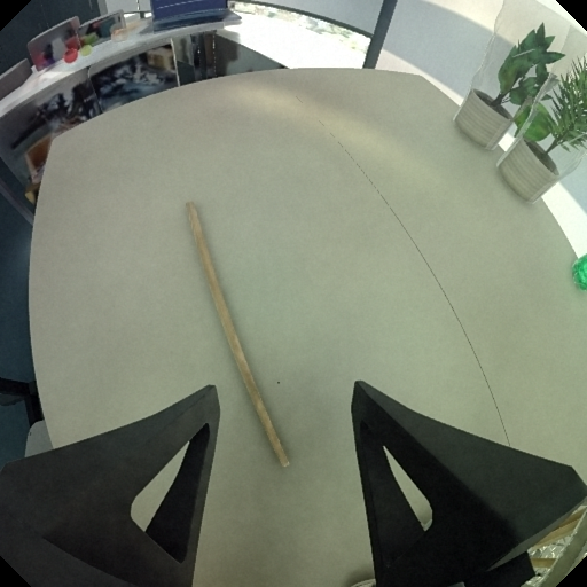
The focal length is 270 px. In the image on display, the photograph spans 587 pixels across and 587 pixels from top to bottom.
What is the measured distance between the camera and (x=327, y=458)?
17.6 centimetres

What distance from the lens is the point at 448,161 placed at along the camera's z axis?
1.058 feet

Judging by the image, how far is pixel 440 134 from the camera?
350mm

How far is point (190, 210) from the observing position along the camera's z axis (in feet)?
0.76

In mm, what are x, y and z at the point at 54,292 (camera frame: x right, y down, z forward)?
(-235, -1, 194)

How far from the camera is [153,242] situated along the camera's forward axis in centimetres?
22.4

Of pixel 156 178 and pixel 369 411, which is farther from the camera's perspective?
pixel 156 178

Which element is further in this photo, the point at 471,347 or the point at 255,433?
the point at 471,347

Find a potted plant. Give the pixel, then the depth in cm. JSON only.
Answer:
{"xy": [478, 114], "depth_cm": 31.1}

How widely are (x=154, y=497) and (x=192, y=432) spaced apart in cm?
16.3

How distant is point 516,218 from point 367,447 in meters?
0.42

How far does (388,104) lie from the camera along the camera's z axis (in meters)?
0.36

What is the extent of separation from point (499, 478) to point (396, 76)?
0.68 metres

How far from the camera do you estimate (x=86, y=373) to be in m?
0.17

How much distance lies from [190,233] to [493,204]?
0.40 meters

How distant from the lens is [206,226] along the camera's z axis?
23.5 centimetres

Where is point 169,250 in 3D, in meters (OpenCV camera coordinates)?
(-0.111, -0.038, 0.222)

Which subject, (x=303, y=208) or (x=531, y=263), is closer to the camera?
(x=303, y=208)
